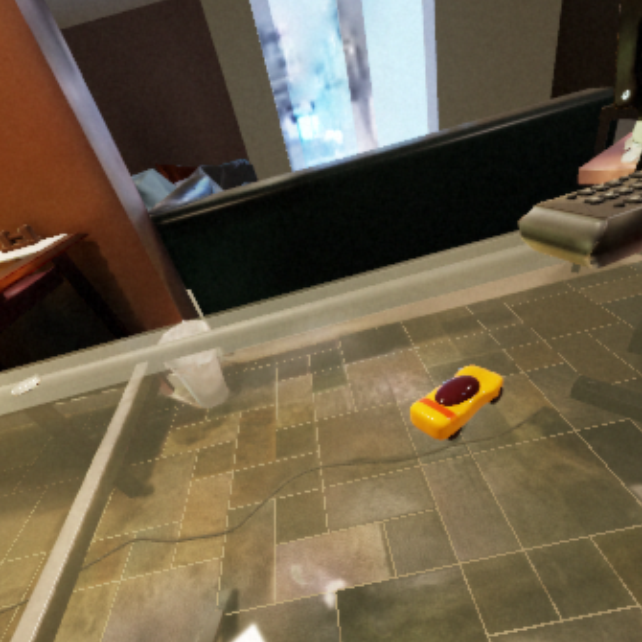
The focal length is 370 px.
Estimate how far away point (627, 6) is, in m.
0.201
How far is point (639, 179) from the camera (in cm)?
19.5
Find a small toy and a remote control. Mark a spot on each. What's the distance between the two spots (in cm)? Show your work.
Small toy: pixel (447, 412), depth: about 22.6 cm
Remote control: pixel (637, 204), depth: about 17.3 cm
Difference in the image plane: about 12.6 cm
Depth difference = 22.6 - 17.3 = 5.3 cm
Total distance = sqrt(difference in the image plane^2 + depth difference^2) = sqrt(12.6^2 + 5.3^2) = 13.7 cm
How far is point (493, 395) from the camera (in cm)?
24.2
